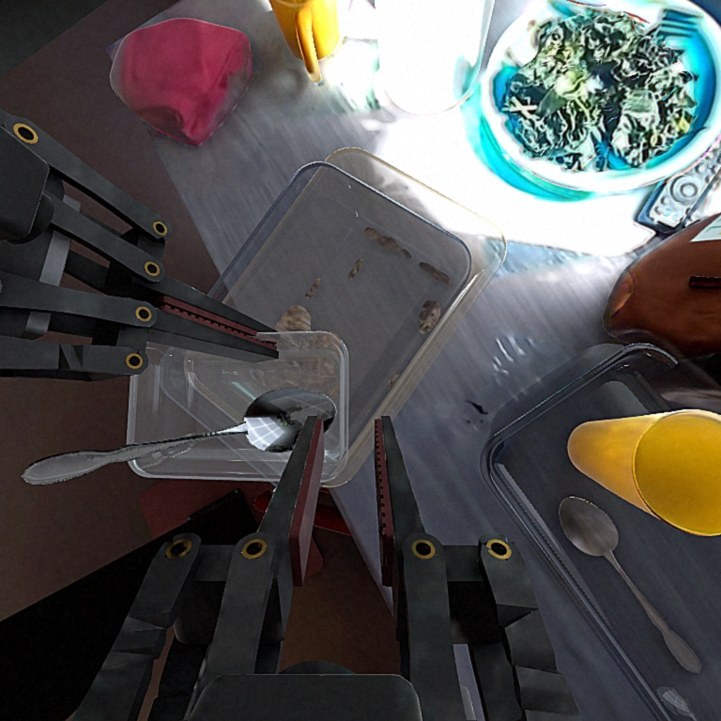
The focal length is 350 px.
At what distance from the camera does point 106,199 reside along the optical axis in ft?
0.435

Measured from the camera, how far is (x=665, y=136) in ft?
1.128

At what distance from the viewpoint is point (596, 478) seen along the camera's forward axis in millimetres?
279

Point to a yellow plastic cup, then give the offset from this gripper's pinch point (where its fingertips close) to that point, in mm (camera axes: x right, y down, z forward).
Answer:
(618, 452), offset (182, 25, 71)

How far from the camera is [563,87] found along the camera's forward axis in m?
0.350

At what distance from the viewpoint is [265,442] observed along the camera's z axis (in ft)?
0.717

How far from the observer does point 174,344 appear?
0.561 feet

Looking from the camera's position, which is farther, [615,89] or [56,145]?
[615,89]

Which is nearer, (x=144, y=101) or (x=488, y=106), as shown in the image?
(x=488, y=106)

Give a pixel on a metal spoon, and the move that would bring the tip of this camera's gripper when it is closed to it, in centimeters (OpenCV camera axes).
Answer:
(263, 416), offset (-5.7, -0.2, 5.6)

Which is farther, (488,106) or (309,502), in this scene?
(488,106)

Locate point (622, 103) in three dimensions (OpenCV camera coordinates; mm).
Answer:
(262, -256, 346)

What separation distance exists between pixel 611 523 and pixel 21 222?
418 millimetres

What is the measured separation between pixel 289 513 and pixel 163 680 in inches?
1.87

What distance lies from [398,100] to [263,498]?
0.651 meters

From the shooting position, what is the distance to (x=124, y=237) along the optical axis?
0.507ft

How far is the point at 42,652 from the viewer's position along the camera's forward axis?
474mm

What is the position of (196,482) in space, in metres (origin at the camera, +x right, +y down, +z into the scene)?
(-0.528, 0.391, 1.117)

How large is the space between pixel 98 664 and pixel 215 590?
2.277ft
